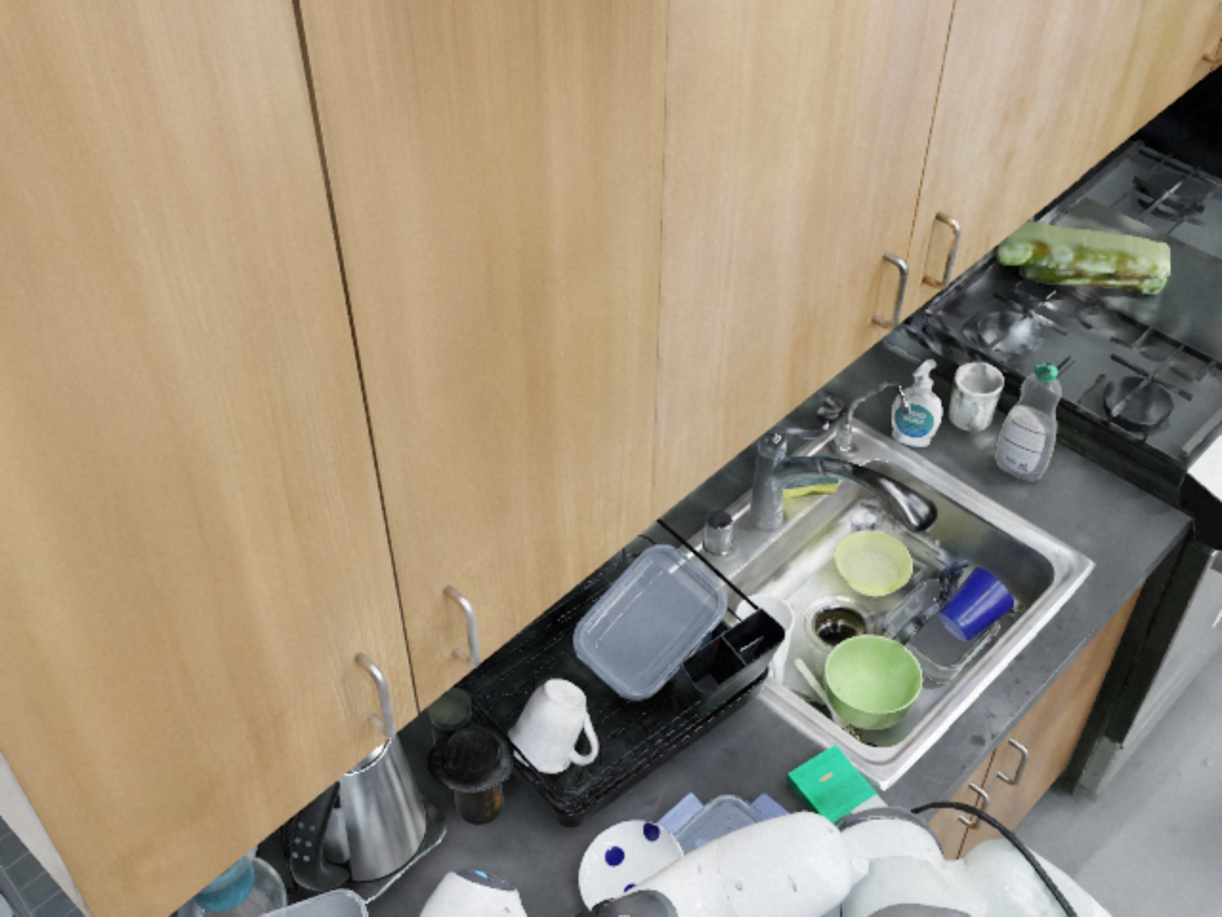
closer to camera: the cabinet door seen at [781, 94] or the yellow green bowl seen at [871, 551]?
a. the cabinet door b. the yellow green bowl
a.
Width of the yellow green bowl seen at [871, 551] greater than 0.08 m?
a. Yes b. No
a.
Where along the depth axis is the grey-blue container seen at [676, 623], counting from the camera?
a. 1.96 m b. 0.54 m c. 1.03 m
a.
